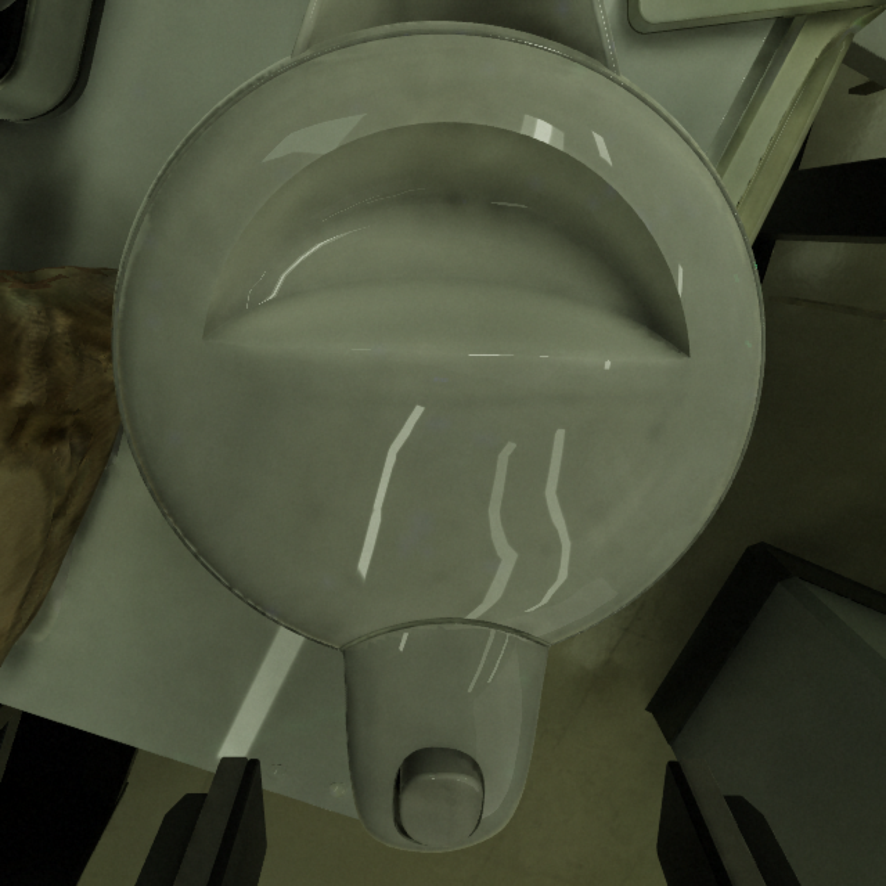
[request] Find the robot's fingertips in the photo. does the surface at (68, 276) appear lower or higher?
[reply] higher
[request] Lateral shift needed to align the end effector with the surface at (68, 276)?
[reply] left by 5.6 inches
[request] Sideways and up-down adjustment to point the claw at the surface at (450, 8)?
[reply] left by 0.1 inches / up by 5.5 inches
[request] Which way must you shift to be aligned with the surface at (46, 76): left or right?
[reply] left
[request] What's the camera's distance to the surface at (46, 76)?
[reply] around 9.9 inches
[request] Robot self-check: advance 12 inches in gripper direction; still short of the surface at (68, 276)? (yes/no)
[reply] no
